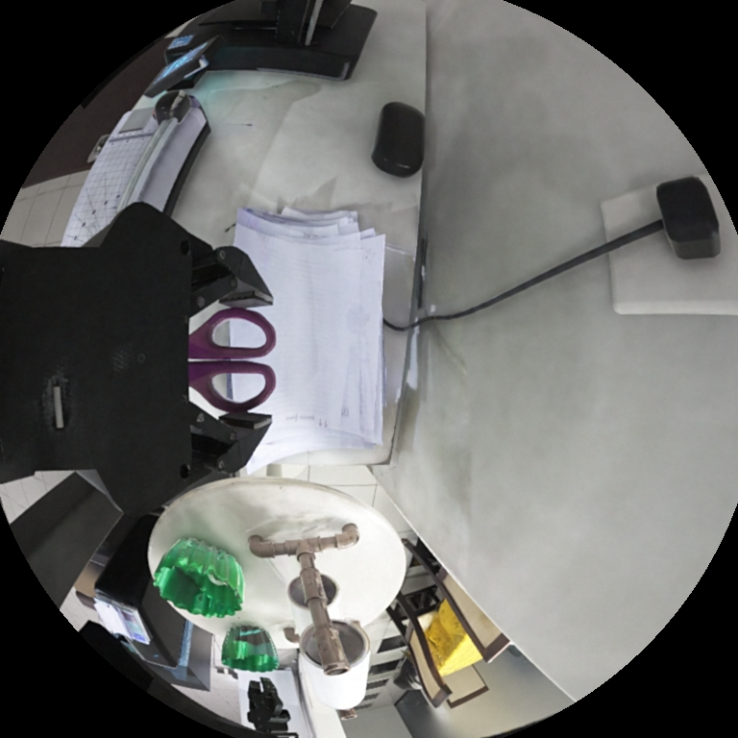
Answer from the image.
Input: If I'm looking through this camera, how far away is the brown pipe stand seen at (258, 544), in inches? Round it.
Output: 15 inches.
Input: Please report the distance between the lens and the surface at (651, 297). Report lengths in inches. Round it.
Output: 3 inches.
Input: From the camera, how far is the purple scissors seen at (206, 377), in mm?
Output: 143 millimeters.
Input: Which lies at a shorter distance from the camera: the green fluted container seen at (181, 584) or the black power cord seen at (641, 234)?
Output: The black power cord.
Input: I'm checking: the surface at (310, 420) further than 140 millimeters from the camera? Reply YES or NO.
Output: YES.
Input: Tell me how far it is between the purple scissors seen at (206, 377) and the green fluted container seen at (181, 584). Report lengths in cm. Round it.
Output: 52 centimeters.
